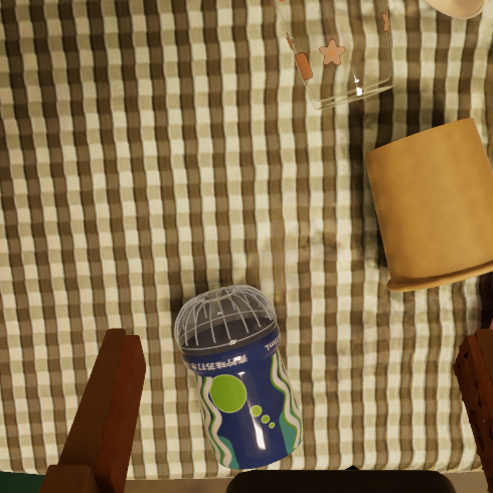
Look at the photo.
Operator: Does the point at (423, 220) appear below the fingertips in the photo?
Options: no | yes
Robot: no
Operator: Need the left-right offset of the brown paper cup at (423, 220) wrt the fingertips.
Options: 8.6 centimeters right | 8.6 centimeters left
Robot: 8.6 centimeters right
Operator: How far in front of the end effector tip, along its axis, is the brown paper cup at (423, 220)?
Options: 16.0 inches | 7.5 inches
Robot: 7.5 inches
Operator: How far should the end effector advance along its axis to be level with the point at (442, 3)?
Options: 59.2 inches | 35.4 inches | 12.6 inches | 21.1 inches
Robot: 12.6 inches
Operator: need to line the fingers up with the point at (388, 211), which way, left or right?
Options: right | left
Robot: right
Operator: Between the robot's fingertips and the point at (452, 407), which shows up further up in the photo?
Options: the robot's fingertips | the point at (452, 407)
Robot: the robot's fingertips
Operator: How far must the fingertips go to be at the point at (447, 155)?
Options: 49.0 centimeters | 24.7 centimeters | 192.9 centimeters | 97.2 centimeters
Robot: 24.7 centimeters
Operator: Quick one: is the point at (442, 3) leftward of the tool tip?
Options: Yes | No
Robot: No
